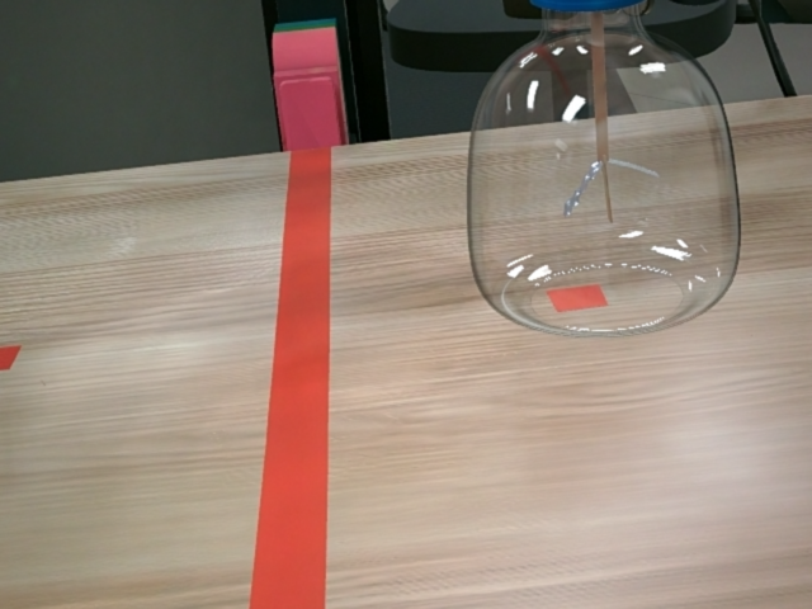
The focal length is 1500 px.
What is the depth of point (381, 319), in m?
0.551
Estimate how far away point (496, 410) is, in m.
0.480
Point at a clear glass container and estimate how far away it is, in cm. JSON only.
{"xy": [596, 147], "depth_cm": 47.7}
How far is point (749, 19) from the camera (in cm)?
211.0
